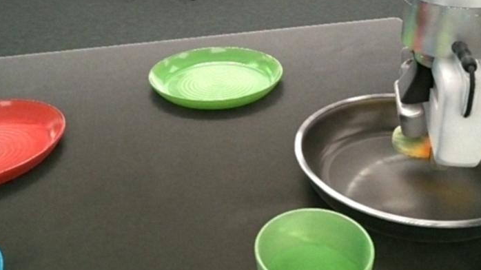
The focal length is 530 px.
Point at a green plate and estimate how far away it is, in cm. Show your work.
Position in the image: (215, 69)
Endpoints: (149, 78), (280, 78)
Span in the image = 280 - 149 = 131 px
True span ≈ 18.4 cm
Distance from the camera = focal length × true span / span in the image = 530 × 18.4 / 131 = 74.4 cm
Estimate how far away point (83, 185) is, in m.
0.541
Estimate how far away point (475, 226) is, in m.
0.424
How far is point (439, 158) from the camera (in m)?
0.431
